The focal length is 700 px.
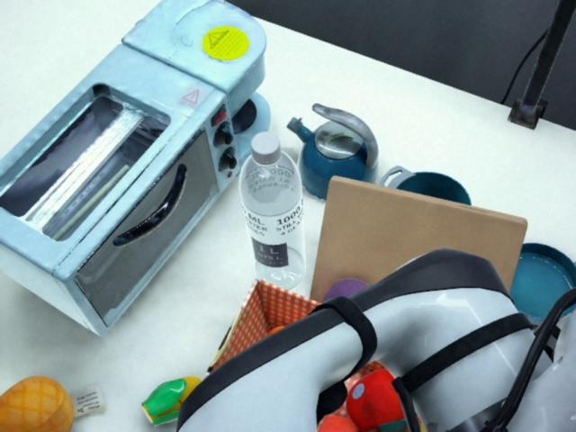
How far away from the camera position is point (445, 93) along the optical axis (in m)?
1.14

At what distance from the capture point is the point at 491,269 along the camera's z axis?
0.47 m

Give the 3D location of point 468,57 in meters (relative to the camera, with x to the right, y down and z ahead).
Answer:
(0.434, -0.382, 1.674)

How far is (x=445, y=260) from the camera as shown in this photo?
18.14 inches

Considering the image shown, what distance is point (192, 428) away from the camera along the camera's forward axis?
0.33 m

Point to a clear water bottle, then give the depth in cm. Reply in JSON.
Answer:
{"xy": [259, 186], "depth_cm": 76.0}

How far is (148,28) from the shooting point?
3.125 ft

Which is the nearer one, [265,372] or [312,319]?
[265,372]

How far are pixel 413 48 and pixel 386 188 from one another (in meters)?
0.91

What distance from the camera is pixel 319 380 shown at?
375mm

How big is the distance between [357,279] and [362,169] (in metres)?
0.18

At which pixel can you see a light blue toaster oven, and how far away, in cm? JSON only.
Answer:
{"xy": [195, 77], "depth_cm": 91.1}

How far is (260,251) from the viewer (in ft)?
2.86

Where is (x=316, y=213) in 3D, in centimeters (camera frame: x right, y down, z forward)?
(4.2, -0.3, 103.2)

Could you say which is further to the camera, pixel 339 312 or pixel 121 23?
pixel 121 23

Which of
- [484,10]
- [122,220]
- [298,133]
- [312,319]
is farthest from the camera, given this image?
[484,10]

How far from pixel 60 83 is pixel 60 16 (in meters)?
0.17

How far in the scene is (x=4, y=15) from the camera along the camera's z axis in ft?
4.23

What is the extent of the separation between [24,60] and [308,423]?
1.07 metres
